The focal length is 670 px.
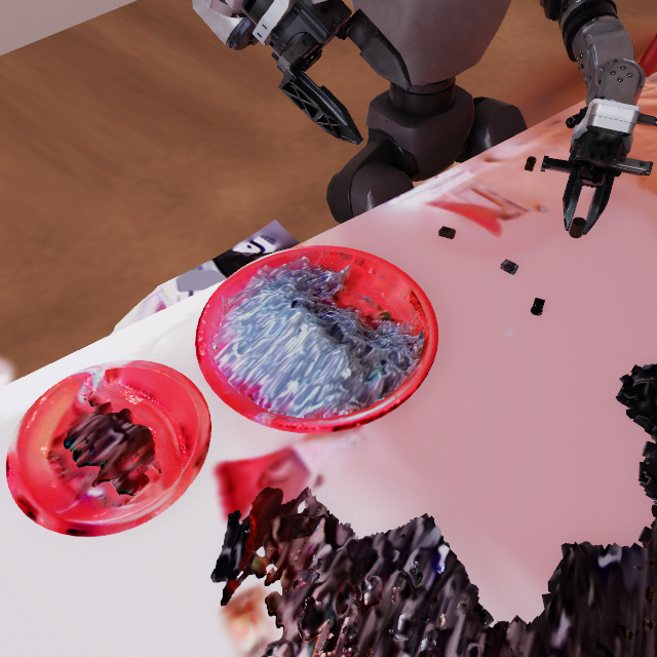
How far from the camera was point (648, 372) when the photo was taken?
603mm

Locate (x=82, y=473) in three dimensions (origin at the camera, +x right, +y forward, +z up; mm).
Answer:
(-208, 567, -123)

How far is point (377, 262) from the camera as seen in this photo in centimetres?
69.7

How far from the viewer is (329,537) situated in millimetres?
519

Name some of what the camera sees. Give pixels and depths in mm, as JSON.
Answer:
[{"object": "small red bowl", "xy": [49, 419], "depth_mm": 596}]

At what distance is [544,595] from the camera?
1.577ft

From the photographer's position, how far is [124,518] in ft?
1.701

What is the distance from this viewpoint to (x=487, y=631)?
1.481 ft

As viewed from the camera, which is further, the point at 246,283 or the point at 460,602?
the point at 246,283

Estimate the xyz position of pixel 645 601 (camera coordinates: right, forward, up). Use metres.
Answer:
(0.224, 0.475, -0.193)

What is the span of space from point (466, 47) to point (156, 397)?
555 mm

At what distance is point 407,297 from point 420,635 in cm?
32.6

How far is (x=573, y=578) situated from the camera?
1.558 feet

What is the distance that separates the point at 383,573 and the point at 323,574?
0.146ft

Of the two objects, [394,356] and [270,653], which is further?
[394,356]

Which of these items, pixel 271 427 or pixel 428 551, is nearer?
pixel 428 551

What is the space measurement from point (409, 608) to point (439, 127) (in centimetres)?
64.4

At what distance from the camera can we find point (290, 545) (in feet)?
1.686
